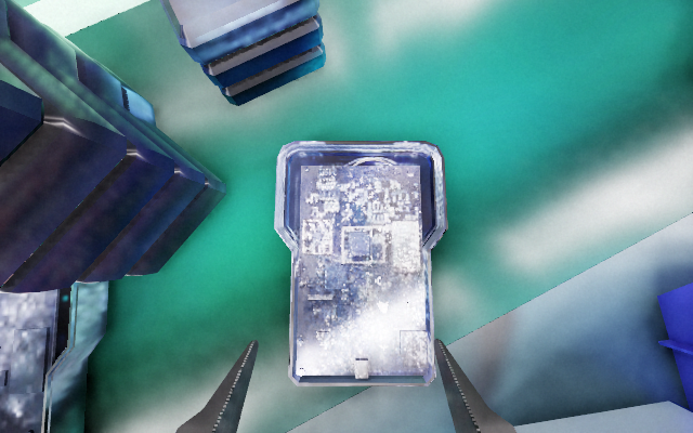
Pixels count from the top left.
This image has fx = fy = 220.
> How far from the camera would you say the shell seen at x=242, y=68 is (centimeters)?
13.9 centimeters
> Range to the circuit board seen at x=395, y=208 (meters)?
0.138 meters
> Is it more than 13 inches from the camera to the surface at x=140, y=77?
No
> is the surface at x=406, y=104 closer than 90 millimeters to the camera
No
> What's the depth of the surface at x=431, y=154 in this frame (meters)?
0.147 meters
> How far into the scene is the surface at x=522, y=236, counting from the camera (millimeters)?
156 millimeters
